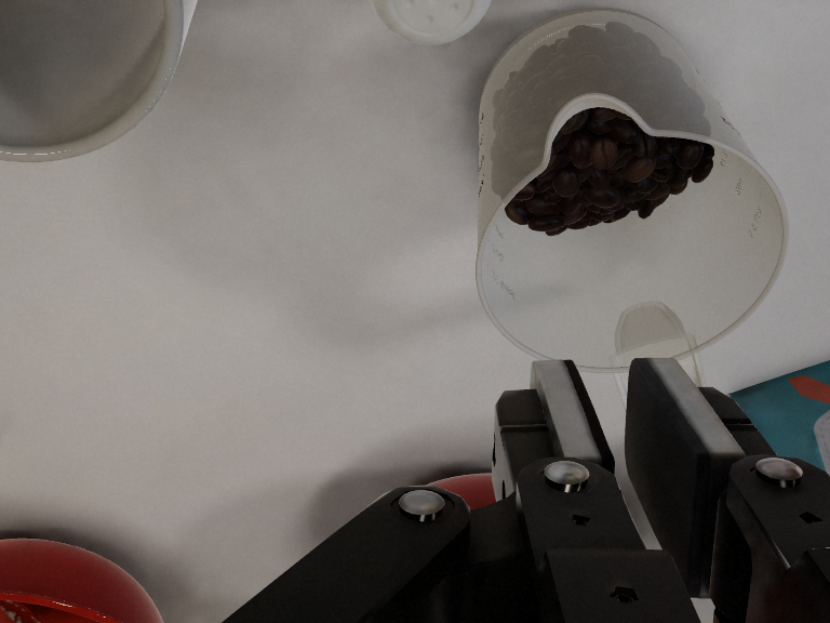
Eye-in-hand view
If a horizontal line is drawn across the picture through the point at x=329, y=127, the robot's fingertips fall below it.
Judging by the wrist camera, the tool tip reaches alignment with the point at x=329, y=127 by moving up.
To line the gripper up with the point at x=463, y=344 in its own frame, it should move 0.3 centimeters to the left and 8.2 centimeters down.
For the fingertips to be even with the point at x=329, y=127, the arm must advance 19.1 centimeters.
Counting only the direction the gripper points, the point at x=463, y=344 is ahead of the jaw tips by 22.8 centimeters.
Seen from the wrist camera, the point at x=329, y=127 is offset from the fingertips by 5.5 centimeters to the left.
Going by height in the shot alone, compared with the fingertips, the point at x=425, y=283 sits higher.
